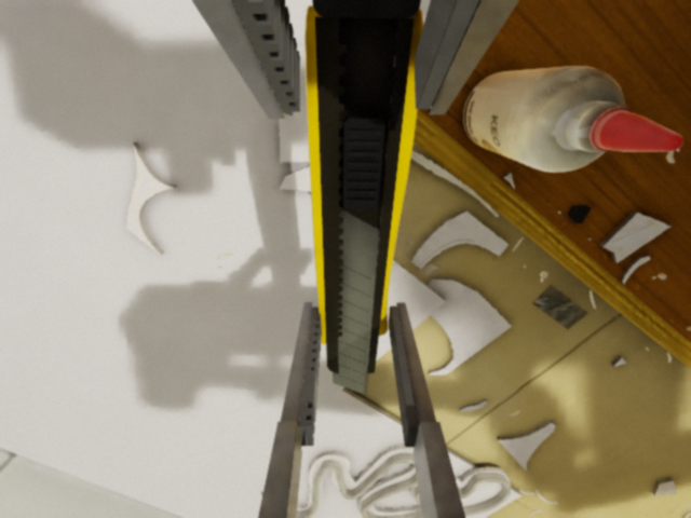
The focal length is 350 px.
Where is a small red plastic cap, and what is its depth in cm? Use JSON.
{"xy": [613, 127], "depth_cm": 14.6}
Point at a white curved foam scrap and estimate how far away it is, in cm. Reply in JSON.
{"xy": [484, 236], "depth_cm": 30.4}
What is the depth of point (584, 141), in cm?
16.4
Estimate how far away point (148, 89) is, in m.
0.254
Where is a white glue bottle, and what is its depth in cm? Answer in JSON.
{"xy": [532, 100], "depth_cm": 17.7}
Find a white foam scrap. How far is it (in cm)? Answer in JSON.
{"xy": [646, 230], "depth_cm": 29.7}
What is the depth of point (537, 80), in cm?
18.2
